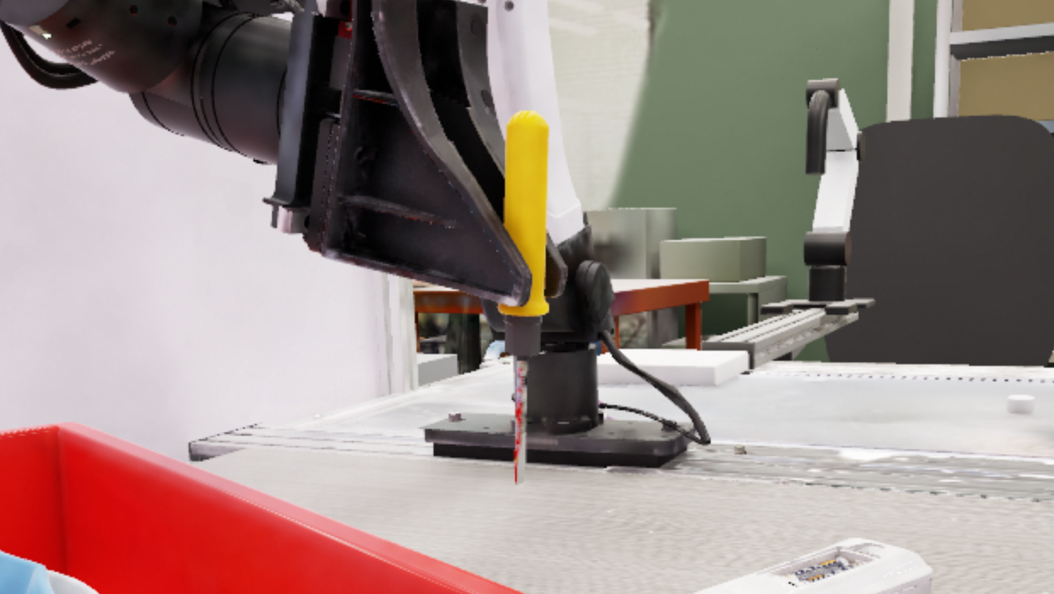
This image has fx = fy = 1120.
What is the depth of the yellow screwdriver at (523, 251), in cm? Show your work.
Physical span: about 14.1 cm
Edge pixels: (523, 111), (523, 483)
Span in pixels = 483 - 111 = 372 px
Depth = focal length * physical span / span in pixels = 1120 * 14.1 / 372 = 42.5 cm
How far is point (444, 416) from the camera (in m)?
1.02
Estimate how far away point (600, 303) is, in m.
0.78
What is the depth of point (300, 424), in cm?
100.4
